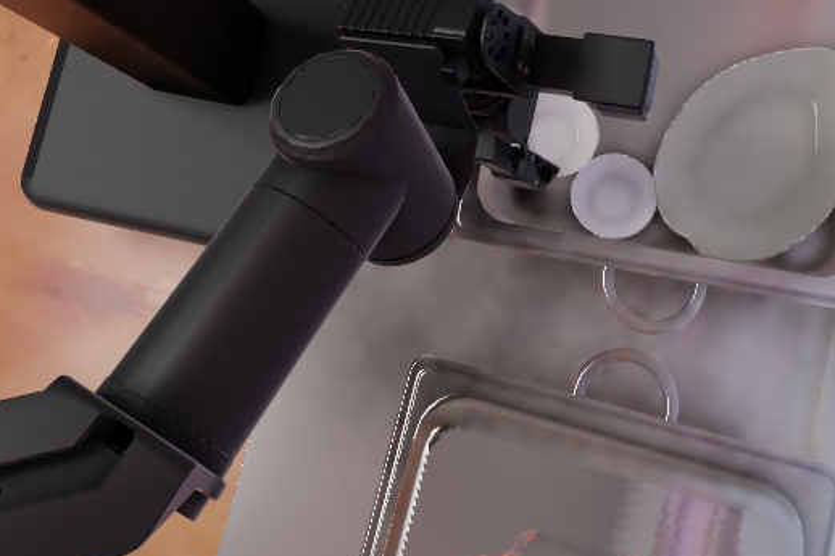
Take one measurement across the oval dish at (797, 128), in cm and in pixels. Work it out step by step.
Real size ≈ 16.7 cm
Edge pixels: (756, 56), (756, 260)
Size in pixels = 260 - 56 = 204 px
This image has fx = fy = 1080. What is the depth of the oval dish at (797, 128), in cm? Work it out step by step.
Distance from the camera = focal length · real size / size in pixels = 1080 · 16.7 / 204 = 88.4 cm
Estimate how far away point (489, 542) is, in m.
0.757
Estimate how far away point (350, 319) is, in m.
1.064
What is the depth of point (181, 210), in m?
1.631
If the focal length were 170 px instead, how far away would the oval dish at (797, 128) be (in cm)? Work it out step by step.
Distance from the camera = focal length · real size / size in pixels = 170 · 16.7 / 204 = 13.9 cm
